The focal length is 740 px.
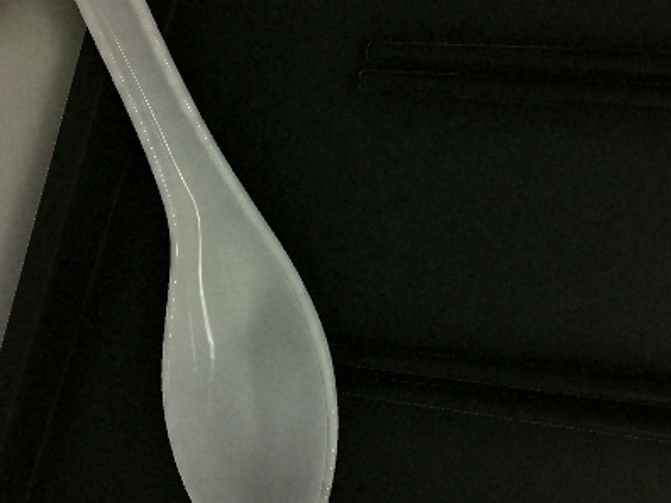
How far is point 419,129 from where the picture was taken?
15.3cm

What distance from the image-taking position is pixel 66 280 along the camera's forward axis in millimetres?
166

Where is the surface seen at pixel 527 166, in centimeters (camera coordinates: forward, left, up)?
(15.1, -3.8, 1.7)

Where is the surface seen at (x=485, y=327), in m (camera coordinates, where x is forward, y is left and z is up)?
(0.158, -0.032, -0.016)

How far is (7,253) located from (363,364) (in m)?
0.092

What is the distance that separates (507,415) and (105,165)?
0.102 meters

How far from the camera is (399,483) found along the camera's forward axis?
16.8 cm

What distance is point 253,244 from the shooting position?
0.518ft

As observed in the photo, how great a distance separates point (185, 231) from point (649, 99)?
0.311 feet

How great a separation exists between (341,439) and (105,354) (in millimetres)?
60

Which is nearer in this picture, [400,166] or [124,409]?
[400,166]

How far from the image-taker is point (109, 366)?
17.5 centimetres

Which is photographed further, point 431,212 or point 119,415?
point 119,415

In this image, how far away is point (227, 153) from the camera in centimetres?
16.1

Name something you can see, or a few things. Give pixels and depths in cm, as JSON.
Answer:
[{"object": "white spoon", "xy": [239, 337], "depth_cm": 16.4}]

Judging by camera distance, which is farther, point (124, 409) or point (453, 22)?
point (124, 409)

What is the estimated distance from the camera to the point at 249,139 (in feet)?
0.523

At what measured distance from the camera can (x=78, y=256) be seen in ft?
0.544
